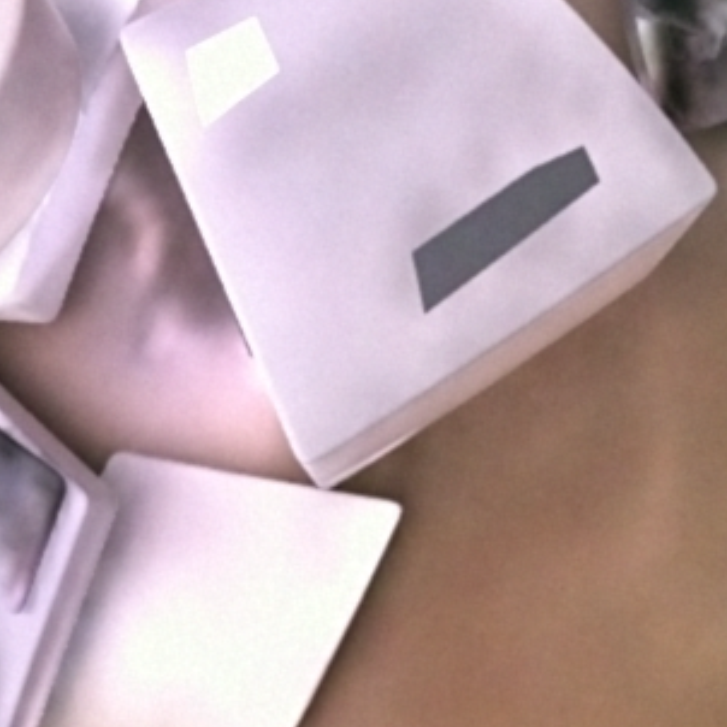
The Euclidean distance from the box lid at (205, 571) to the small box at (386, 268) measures 6.9 cm.
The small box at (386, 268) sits 11.5 cm from the camera.
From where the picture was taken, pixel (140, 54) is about 12.4 cm away.
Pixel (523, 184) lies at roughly 11.9 cm from the camera.
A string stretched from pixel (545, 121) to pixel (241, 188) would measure 5.5 cm.
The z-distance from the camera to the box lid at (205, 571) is 13.7 cm.
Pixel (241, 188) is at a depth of 11.7 cm.
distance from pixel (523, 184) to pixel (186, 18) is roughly 7.1 cm
